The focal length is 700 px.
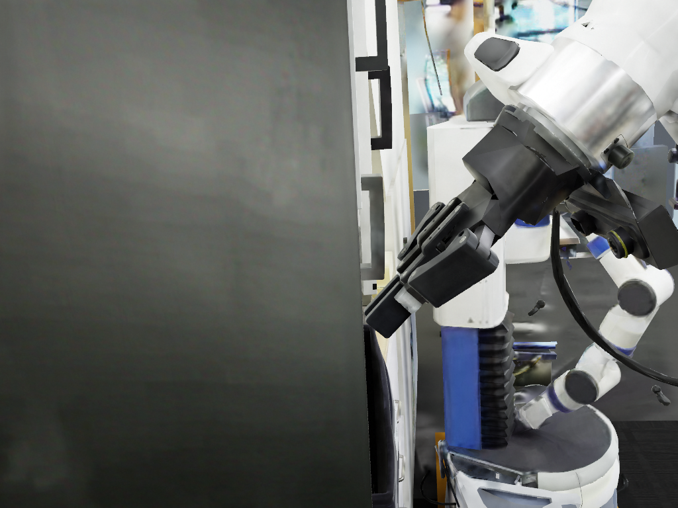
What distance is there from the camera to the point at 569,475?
1.977 meters

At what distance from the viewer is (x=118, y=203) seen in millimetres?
360

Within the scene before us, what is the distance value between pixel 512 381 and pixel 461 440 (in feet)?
0.779

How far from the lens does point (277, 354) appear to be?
384mm

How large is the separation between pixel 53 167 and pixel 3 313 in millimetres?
85

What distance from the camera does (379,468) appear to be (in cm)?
78.6

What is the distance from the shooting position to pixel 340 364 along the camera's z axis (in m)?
0.386

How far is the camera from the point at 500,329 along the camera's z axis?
6.529ft

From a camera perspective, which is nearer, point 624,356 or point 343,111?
point 343,111

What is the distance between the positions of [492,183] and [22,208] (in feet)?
0.911

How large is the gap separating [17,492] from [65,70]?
24.0 centimetres

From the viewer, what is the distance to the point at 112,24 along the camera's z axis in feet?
1.110

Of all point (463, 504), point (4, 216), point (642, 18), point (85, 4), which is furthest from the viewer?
point (463, 504)

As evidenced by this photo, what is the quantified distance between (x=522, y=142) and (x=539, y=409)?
1810mm

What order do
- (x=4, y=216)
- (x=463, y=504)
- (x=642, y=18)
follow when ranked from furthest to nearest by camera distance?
(x=463, y=504), (x=642, y=18), (x=4, y=216)

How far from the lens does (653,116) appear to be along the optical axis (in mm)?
444

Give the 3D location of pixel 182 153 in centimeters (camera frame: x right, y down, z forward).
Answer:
(-7.9, -5.1, 35.5)

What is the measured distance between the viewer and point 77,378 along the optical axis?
0.385m

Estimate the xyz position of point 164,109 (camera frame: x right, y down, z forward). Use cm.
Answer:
(-8.7, -7.2, 34.9)

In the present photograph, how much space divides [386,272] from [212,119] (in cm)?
141.3

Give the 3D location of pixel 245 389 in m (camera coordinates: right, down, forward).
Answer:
(-0.052, 0.075, 0.389)

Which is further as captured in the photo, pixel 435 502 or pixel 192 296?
pixel 435 502

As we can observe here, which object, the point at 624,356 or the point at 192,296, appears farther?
the point at 624,356
